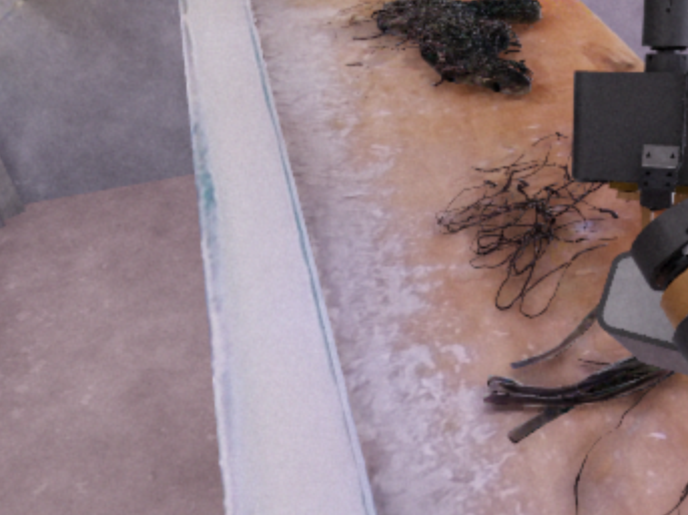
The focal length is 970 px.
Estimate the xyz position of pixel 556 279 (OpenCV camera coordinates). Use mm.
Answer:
(207, 21, 938)

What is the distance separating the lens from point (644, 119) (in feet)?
2.43

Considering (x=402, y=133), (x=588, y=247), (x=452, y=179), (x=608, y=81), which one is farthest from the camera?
(x=402, y=133)

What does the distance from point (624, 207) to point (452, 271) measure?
0.20m

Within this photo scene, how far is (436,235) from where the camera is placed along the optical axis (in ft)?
3.36

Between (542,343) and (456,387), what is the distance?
91 millimetres

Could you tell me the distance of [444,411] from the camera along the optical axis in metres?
0.83

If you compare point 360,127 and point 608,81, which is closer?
point 608,81

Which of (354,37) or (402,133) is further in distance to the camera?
(354,37)

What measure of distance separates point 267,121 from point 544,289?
41.6 centimetres

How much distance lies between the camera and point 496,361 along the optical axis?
34.20 inches

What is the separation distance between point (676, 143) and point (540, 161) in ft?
1.20

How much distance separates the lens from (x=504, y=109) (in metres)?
1.20

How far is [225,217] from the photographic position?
1026mm

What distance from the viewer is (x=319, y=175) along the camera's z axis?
45.41 inches

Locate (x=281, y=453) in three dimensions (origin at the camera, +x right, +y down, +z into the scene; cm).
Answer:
(-4.7, 14.9, 76.4)

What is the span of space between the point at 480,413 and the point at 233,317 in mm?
240

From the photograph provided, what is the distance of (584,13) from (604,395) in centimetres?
74.7

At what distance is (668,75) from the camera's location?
0.73m

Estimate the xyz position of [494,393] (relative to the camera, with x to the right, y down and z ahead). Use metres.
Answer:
(0.128, 0.115, 0.830)

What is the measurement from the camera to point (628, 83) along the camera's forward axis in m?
0.74

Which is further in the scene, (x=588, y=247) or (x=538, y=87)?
(x=538, y=87)

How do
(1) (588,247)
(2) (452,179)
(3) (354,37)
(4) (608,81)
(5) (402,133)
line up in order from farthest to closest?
1. (3) (354,37)
2. (5) (402,133)
3. (2) (452,179)
4. (1) (588,247)
5. (4) (608,81)
